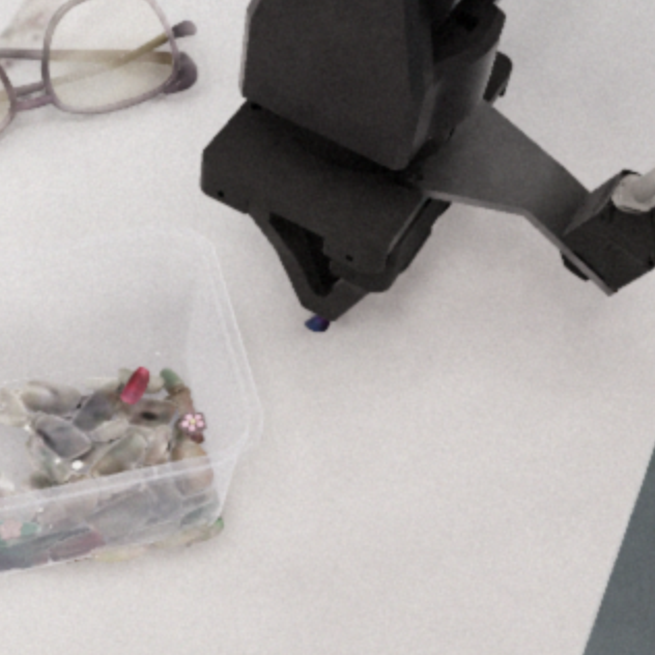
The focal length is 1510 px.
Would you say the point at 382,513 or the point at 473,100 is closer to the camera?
the point at 473,100

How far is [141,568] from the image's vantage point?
50.5 centimetres

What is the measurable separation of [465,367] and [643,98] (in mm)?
181

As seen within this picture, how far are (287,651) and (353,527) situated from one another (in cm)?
5.3

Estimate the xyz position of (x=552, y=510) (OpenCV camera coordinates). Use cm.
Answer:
(7.8, 6.4, 51.8)

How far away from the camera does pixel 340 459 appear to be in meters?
0.535

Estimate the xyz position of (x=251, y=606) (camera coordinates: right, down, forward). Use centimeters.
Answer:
(-2.5, 9.2, 49.4)

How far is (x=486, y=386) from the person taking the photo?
1.826 ft

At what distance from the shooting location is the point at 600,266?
465mm

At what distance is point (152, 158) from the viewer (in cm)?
64.4

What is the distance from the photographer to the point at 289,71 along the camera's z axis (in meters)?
0.435

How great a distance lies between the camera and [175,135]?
654 mm

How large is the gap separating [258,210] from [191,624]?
0.139 metres

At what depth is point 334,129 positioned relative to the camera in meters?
0.442

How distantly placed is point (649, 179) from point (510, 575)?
0.142 m
